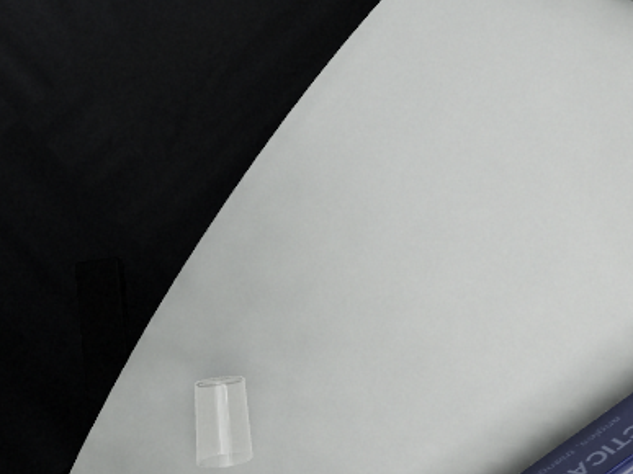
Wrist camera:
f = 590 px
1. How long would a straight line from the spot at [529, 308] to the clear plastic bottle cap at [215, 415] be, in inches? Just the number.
6.0
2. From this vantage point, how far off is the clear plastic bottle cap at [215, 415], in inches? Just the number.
9.8
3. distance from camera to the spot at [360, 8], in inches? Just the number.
40.9
